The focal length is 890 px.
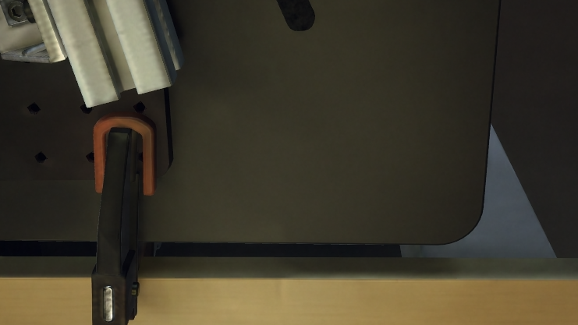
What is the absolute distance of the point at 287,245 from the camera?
1356 mm

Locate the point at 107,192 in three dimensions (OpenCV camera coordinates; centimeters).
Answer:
(-8.4, 1.4, 41.0)

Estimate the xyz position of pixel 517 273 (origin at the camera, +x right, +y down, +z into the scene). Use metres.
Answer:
(0.120, 0.058, 0.472)

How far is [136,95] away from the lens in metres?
0.42

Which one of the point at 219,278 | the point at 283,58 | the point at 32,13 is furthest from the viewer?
the point at 219,278

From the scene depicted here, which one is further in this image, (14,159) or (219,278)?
(219,278)

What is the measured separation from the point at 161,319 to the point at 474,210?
0.18 m

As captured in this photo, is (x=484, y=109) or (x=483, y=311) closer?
(x=484, y=109)

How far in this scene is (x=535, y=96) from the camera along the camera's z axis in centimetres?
125.8

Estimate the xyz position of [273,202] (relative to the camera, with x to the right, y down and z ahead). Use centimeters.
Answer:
(-0.8, 2.0, 45.3)

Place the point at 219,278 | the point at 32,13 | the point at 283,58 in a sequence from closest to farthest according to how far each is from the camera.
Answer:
the point at 32,13 → the point at 283,58 → the point at 219,278

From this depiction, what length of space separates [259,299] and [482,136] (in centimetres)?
14.4

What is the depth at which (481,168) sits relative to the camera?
17.47 inches

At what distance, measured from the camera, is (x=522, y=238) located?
0.54m

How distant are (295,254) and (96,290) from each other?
3.116 ft

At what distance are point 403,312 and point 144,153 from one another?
0.16 m

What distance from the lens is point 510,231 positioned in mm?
548

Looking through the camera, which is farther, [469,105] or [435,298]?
[435,298]

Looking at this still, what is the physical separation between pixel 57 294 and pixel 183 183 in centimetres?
9.7

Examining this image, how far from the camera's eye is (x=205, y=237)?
461mm

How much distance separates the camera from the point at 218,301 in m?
0.47

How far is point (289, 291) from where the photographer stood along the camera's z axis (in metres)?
0.47

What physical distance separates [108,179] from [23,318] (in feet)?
0.40
